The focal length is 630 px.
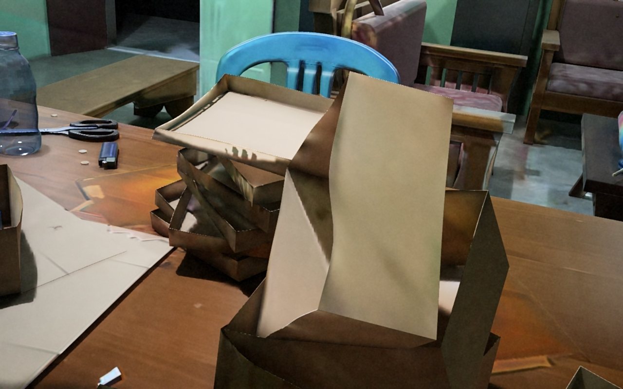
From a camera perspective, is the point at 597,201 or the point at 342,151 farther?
the point at 597,201

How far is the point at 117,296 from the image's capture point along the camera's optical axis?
58.5 centimetres

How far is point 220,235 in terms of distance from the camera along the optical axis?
658 mm

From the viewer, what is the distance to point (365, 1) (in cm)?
241.6

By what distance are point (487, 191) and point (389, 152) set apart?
0.126m

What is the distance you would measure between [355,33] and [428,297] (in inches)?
73.37

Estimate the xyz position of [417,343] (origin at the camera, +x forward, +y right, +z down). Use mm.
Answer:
(338, 57, 81)

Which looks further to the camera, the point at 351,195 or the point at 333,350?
the point at 333,350

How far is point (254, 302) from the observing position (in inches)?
18.00

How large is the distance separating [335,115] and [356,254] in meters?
0.123

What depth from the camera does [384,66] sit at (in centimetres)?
148.8

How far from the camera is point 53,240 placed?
67.5 cm

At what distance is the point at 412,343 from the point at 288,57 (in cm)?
128.5

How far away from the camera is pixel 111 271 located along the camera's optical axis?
2.054ft

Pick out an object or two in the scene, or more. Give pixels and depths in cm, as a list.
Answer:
- large flat cardboard sheets (46, 307): 56.7 cm
- tilted cardboard box (341, 203): 33.3 cm
- cardboard lid (255, 129): 64.2 cm

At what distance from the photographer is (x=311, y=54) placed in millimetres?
1543

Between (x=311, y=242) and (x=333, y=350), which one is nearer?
(x=333, y=350)

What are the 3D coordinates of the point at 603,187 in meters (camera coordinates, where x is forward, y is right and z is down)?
(2.139, 1.000, -0.022)
